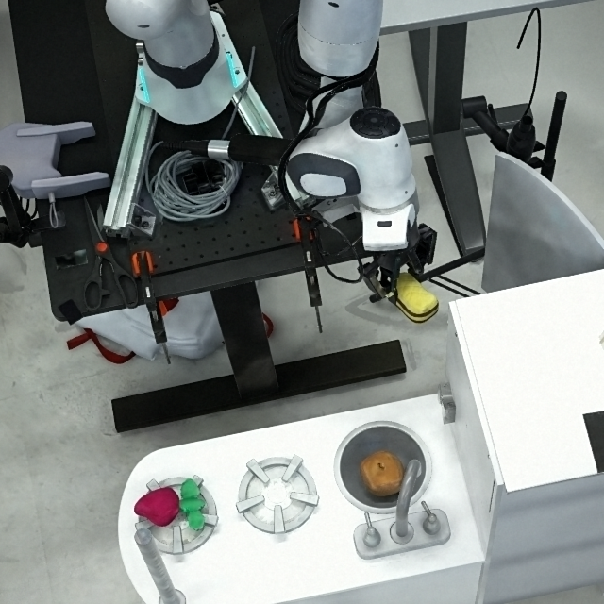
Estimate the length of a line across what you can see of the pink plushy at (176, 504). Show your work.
True size ≈ 11.5 cm
Edges: (135, 504), (204, 504)
Apparent size = 204 - 135 = 69 px
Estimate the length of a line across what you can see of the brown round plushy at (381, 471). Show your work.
True size ≈ 7.6 cm
Edges: (372, 453), (393, 493)
Apparent size = sqrt((393 - 372)^2 + (493 - 453)^2) = 45 px
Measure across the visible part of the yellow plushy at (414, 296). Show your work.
True size ≈ 4.9 cm
Edges: (402, 311), (423, 287)
Apparent size = sqrt((423 - 402)^2 + (311 - 287)^2) = 32 px
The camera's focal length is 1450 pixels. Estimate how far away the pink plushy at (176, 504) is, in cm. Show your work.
Distance = focal length * true size / apparent size = 1450 * 11.5 / 69 = 241.7 cm
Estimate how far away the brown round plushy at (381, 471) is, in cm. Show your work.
Distance = focal length * true size / apparent size = 1450 * 7.6 / 45 = 244.9 cm
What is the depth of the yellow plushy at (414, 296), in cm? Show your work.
Distance = focal length * true size / apparent size = 1450 * 4.9 / 32 = 222.0 cm
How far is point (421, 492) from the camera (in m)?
2.414
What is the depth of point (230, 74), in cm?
236.8
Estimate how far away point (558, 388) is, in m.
2.074
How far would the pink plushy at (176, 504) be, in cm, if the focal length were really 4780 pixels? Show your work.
Distance = focal length * true size / apparent size = 4780 * 11.5 / 69 = 796.7 cm
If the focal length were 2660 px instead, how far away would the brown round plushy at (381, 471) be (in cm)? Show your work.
Distance = focal length * true size / apparent size = 2660 * 7.6 / 45 = 449.2 cm
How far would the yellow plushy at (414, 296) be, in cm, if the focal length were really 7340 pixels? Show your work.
Distance = focal length * true size / apparent size = 7340 * 4.9 / 32 = 1123.9 cm
